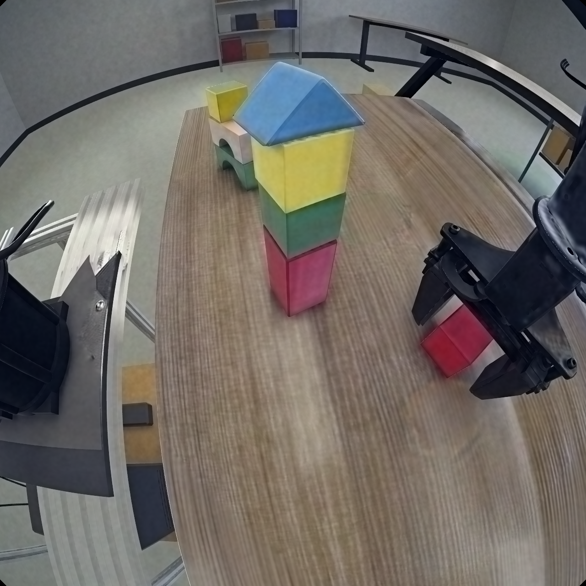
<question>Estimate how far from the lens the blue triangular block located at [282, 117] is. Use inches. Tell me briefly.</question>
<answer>Somewhere near 2.9 inches.</answer>
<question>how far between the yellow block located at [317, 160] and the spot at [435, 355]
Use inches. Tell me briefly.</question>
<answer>Looks like 5.4 inches.</answer>
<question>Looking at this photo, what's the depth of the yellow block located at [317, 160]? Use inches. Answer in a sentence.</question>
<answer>I'd say 3.6 inches.</answer>
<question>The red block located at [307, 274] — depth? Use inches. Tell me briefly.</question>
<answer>Close to 5.9 inches.</answer>
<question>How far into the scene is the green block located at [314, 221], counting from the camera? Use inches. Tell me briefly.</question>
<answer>Maybe 4.7 inches.</answer>
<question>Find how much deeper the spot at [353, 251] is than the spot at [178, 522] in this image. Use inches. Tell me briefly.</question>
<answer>3.9 inches, approximately.</answer>
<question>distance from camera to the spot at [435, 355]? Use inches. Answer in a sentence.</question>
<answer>It's roughly 6.4 inches from the lens.</answer>
